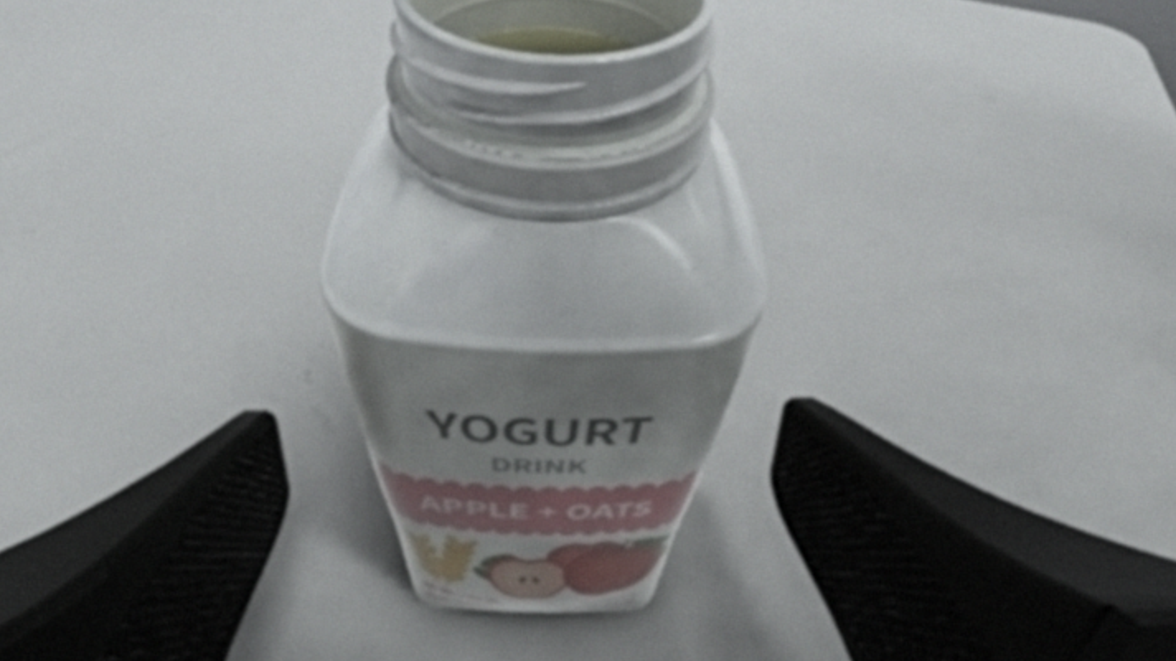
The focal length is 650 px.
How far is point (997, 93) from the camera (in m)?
0.311
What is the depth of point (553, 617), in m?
0.145
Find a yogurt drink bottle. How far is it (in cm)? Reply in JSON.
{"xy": [525, 211], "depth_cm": 6.9}
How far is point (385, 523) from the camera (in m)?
0.158
